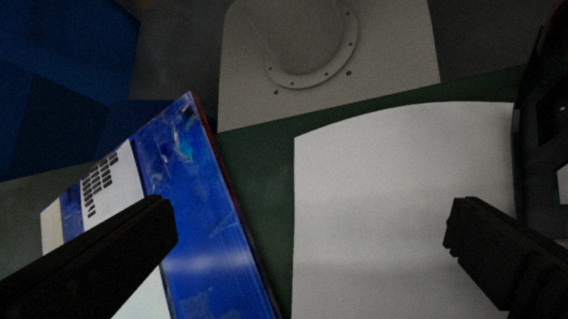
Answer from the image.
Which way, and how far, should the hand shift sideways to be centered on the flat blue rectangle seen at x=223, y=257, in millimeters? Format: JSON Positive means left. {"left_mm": 55}
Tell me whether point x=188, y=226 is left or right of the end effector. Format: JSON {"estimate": "left"}
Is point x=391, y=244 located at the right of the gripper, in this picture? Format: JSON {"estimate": true}
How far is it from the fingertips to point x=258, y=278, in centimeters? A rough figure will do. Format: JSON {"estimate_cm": 8}
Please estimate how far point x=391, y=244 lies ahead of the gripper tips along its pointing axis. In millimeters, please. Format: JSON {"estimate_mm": 33}
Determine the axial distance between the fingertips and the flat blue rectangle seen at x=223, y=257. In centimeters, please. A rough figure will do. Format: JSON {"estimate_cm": 6}
